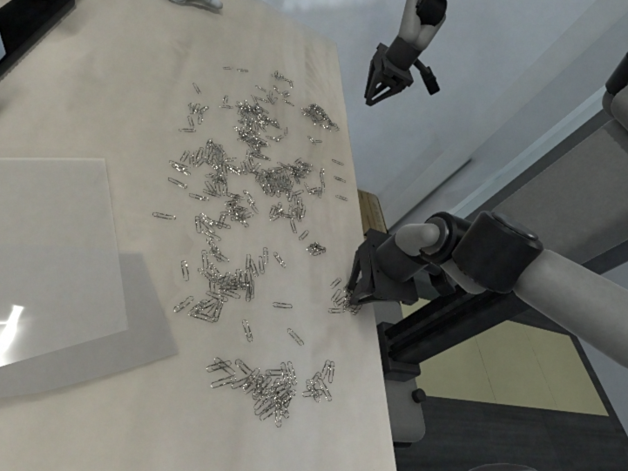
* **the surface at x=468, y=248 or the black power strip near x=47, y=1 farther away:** The black power strip near x=47, y=1.
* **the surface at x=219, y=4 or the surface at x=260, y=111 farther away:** The surface at x=219, y=4.
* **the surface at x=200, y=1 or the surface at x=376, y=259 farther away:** The surface at x=200, y=1.
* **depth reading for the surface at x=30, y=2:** 56.0 cm.
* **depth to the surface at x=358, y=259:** 50.5 cm.
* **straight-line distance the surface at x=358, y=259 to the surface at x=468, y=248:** 18.7 cm.
